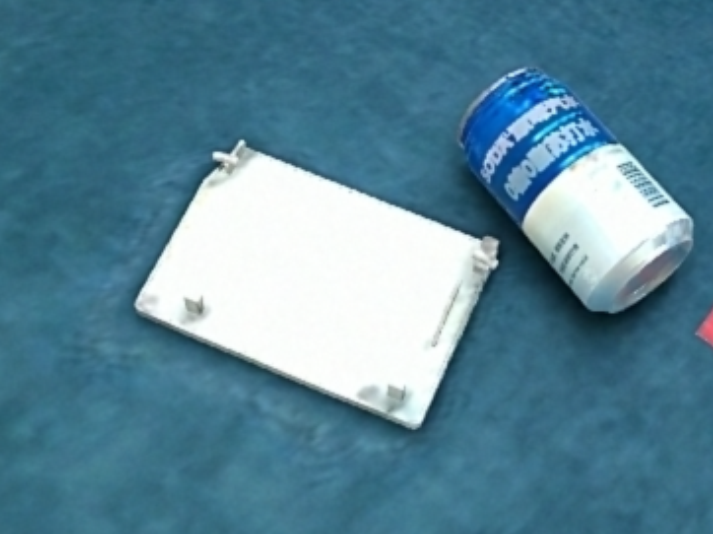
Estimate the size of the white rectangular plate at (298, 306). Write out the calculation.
True size ≈ 14.9 cm
Edge pixels: (181, 220), (460, 337)
Size in the image = √((460 − 181)² + (337 − 220)²) = 303 px
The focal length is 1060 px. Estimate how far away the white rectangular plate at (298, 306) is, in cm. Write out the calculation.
Depth = focal length × true size ÷ size in the image = 1060 × 14.9 ÷ 303 = 52.1 cm
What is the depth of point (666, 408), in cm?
49.8
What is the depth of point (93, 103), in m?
0.56
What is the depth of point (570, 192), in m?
0.49
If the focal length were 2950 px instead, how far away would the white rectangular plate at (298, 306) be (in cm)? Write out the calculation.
Depth = focal length × true size ÷ size in the image = 2950 × 14.9 ÷ 303 = 145.1 cm
